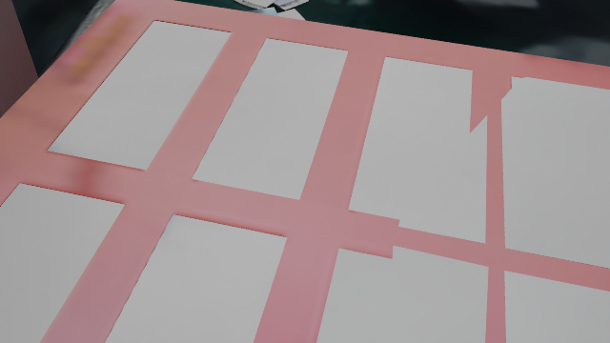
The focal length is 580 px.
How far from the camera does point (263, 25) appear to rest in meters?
0.365

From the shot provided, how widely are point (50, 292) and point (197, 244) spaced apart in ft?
0.190

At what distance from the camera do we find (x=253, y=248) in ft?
0.785

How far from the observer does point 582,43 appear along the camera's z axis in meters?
0.492

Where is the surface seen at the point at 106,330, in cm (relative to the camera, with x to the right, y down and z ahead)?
(-7.2, 5.8, 21.0)

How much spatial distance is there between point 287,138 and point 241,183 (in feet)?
0.124

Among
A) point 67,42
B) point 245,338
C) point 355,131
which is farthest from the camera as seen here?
point 67,42

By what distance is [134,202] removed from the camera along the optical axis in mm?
255

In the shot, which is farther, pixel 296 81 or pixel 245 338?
pixel 296 81

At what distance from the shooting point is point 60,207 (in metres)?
0.252

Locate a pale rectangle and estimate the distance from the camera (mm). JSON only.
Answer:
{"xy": [300, 89], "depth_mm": 319}

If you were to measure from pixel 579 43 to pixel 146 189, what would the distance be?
399 millimetres

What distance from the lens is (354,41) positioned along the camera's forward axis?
1.165 feet

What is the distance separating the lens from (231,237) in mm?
243

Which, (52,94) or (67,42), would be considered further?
(67,42)

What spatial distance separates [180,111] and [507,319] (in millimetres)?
185

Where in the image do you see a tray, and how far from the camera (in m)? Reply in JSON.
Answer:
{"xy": [84, 318], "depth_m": 0.213}

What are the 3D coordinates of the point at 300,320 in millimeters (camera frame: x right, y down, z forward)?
(-2, 56, 216)

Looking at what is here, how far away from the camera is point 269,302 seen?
0.725 feet
